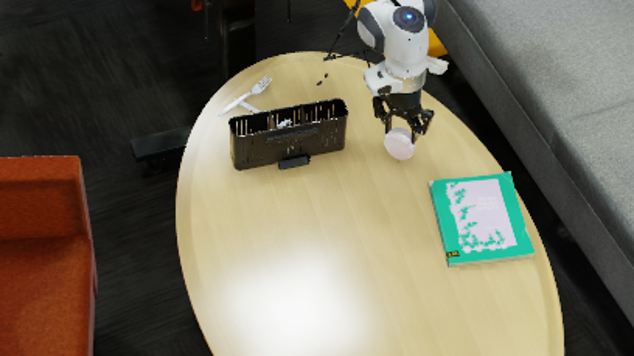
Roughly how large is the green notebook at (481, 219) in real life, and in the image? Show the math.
Actual size ≈ 19.4 cm
Edges: (438, 230), (520, 210)
Size in the image = √((520 − 438)² + (230 − 210)²) = 84 px
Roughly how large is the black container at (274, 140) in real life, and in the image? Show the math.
Actual size ≈ 25.9 cm
Edges: (229, 141), (346, 120)
Size in the image = √((346 − 229)² + (141 − 120)²) = 119 px
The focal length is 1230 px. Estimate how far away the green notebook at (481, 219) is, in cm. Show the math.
Depth = focal length × actual size / size in the image = 1230 × 19.4 / 84 = 284.1 cm
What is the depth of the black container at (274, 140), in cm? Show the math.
Depth = focal length × actual size / size in the image = 1230 × 25.9 / 119 = 267.7 cm
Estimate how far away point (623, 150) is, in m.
3.049
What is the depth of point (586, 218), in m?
3.090
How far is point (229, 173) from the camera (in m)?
2.711
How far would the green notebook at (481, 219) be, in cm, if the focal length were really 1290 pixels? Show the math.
Depth = focal length × actual size / size in the image = 1290 × 19.4 / 84 = 297.9 cm
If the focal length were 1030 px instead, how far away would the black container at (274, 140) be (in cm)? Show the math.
Depth = focal length × actual size / size in the image = 1030 × 25.9 / 119 = 224.2 cm
